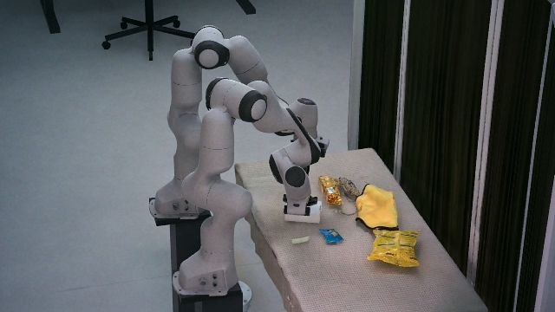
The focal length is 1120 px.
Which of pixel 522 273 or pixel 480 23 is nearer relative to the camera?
pixel 522 273

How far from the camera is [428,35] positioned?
169.21 inches

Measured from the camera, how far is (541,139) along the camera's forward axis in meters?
3.45

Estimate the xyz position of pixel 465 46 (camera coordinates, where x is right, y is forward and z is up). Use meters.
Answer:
(0.693, 4.122, 0.405)

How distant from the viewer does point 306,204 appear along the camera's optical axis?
387.9cm

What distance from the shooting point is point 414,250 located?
157.55 inches

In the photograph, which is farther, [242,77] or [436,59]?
[436,59]

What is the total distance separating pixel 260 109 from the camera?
3482mm

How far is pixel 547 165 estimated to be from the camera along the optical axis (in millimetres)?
3259

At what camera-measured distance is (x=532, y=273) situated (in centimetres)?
345.3

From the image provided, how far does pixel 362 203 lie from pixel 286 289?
54.1 cm

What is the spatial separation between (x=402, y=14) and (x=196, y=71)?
972mm

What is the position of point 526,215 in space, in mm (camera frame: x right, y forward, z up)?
(827, 3708, -197)

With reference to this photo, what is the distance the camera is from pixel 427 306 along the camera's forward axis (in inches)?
145.97

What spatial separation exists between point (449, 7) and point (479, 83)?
1.000ft

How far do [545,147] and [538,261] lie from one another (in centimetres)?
34.0

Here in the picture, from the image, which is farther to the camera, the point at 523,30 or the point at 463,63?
the point at 463,63
